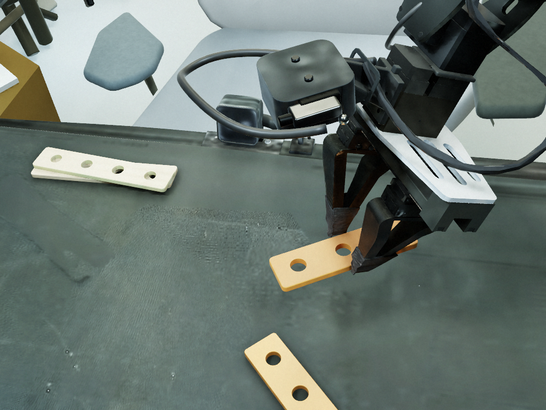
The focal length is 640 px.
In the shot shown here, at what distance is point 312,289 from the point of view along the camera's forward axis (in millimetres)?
550

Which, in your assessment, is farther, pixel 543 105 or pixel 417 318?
pixel 543 105

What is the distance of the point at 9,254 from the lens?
599mm

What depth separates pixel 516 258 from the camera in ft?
1.83

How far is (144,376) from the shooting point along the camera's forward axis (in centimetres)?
50.3

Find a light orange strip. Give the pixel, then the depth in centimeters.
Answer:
[315, 254], 48.0 centimeters

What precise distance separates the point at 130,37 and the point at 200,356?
0.81m

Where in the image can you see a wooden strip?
[166,175]

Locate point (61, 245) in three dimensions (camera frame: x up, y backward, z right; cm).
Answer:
(-3.8, -60.3, -19.8)

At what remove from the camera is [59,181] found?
0.66 meters

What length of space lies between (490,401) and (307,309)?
0.16 meters

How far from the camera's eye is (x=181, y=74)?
1.285 feet

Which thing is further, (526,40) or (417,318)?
(526,40)

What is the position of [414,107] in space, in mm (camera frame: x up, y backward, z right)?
(59, -386, 84)

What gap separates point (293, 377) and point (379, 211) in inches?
6.26

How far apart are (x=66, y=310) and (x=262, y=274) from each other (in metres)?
0.17

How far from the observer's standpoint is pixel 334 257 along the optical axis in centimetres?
47.8

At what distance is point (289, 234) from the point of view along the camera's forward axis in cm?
59.4

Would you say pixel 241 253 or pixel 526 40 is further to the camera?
pixel 526 40
